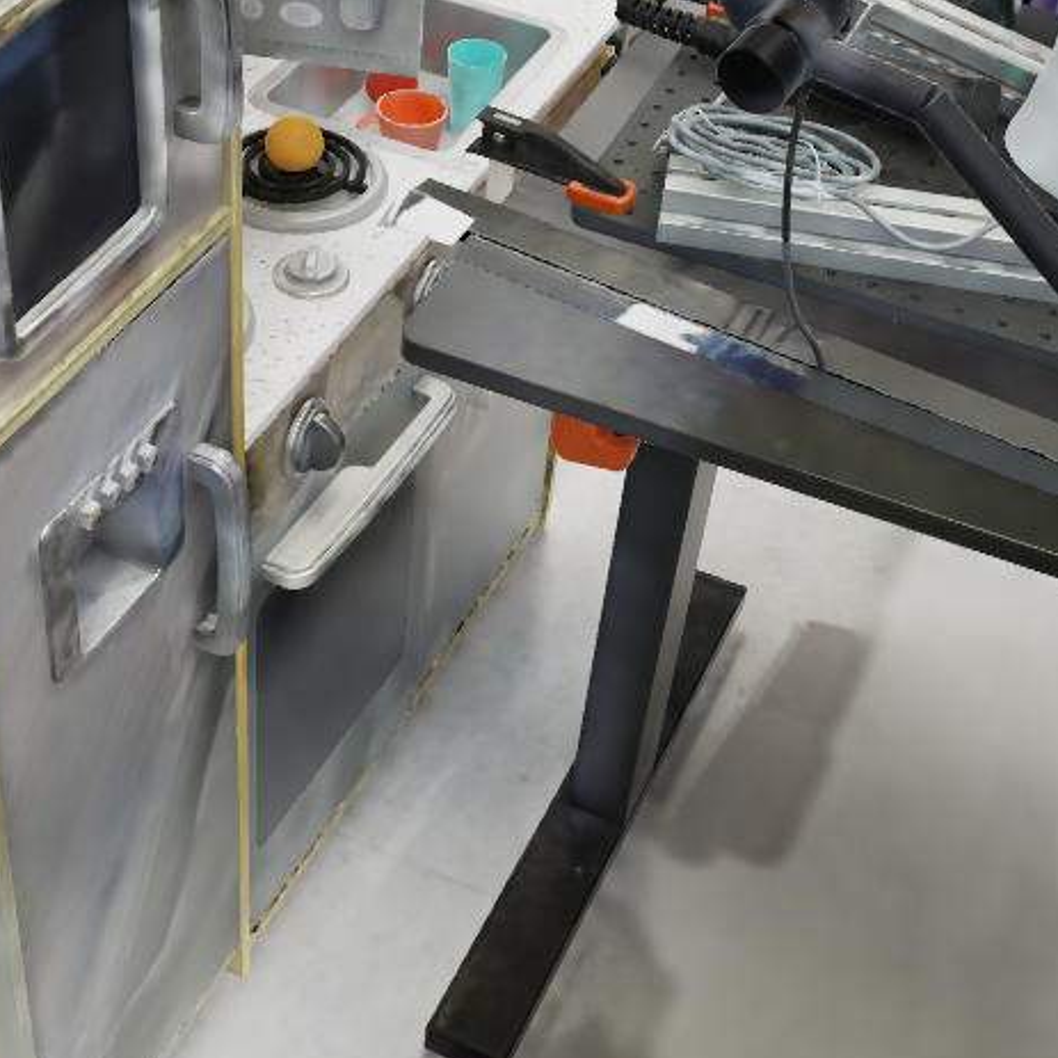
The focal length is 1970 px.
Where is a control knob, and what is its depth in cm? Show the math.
Position in the image: (318, 455)
Endpoints: (319, 405), (319, 470)
Apparent span = 470 - 405 = 65 px
True span ≈ 4.5 cm
Distance from the camera = focal length × true span / apparent span = 1970 × 4.5 / 65 = 136.4 cm
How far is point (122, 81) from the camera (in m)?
0.955
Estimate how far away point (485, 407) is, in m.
1.346
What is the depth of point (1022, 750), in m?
1.832
